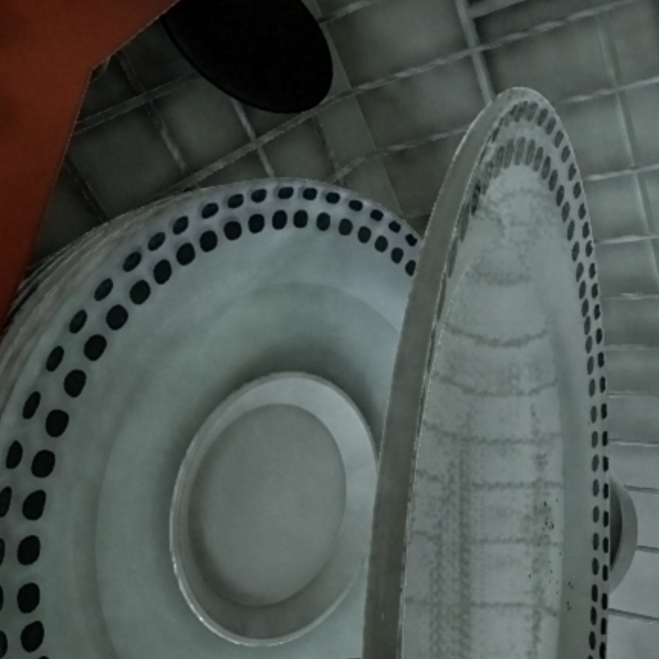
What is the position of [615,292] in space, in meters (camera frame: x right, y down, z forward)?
(0.167, -0.021, 0.374)

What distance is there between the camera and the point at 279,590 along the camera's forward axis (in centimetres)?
27.6

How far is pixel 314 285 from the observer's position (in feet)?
0.977

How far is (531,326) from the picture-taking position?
0.239 metres

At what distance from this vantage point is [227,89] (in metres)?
0.311

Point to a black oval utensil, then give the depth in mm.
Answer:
(280,64), 340 mm

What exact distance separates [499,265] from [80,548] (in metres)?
0.152

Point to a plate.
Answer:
(505, 448)

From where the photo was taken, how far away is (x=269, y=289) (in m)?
0.281

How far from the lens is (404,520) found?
0.088 m

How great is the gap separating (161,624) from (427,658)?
5.13 inches

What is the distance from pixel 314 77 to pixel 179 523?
0.218m

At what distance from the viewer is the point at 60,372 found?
0.692ft

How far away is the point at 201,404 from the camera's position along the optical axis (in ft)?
0.851

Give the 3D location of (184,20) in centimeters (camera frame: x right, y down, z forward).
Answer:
(-5.5, -12.7, 31.0)
